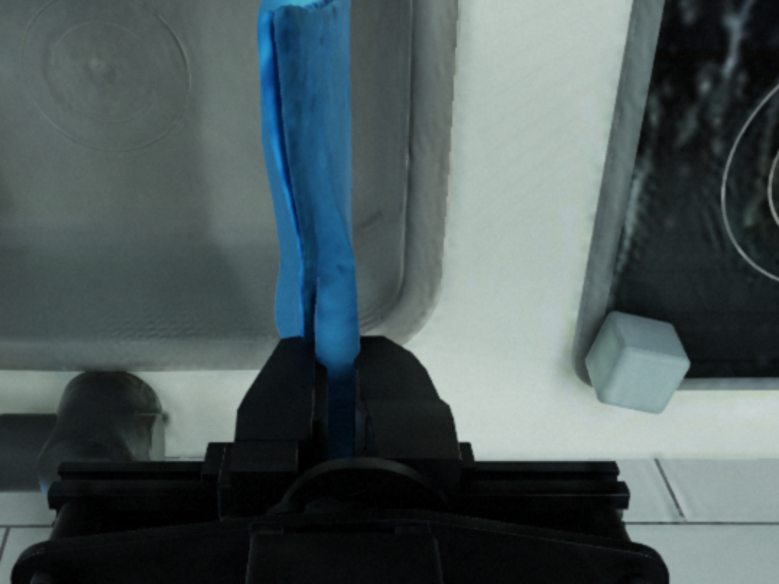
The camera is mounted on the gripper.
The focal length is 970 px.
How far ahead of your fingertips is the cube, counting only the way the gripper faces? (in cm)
10.3
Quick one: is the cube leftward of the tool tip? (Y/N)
N
